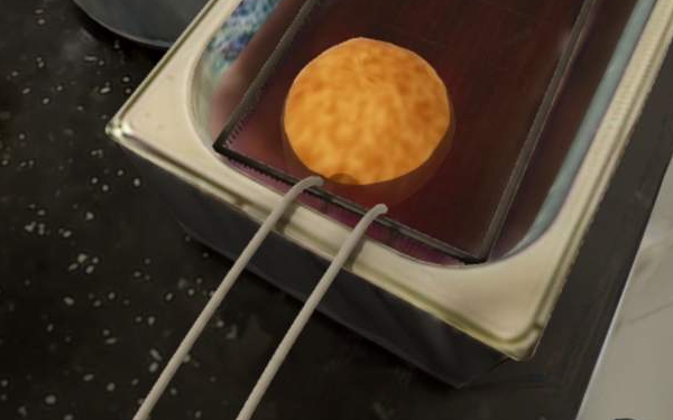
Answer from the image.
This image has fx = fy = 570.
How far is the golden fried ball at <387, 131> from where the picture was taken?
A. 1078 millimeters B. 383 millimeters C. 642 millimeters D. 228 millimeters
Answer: D
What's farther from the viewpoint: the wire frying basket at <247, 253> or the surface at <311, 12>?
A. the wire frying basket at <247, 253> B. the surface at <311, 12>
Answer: B
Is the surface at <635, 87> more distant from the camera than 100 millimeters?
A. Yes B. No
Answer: A
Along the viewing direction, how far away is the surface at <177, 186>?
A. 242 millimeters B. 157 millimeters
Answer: A
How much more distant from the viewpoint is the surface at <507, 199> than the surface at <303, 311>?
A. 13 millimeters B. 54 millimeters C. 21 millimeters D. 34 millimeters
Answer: D
